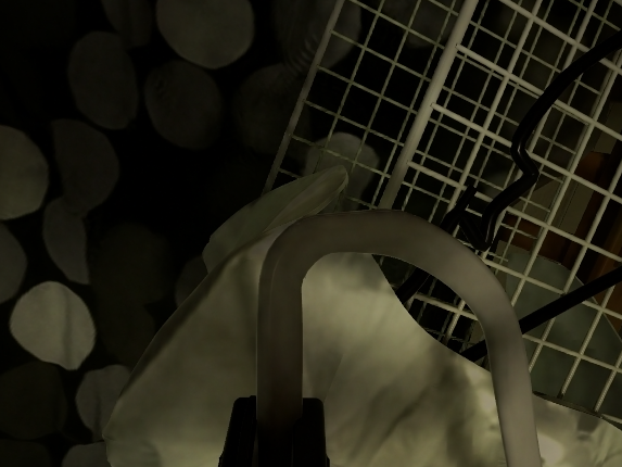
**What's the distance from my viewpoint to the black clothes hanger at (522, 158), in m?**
Approximately 0.271 meters.

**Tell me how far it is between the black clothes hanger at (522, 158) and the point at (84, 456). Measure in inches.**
20.8 inches or so.

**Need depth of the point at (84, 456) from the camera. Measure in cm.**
Close to 59.7 centimeters.

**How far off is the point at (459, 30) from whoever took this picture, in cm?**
The camera is 25.3 centimeters from the point at (459, 30).

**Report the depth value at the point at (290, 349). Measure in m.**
The camera is 0.127 meters from the point at (290, 349).

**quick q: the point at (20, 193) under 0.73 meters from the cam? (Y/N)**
Y.

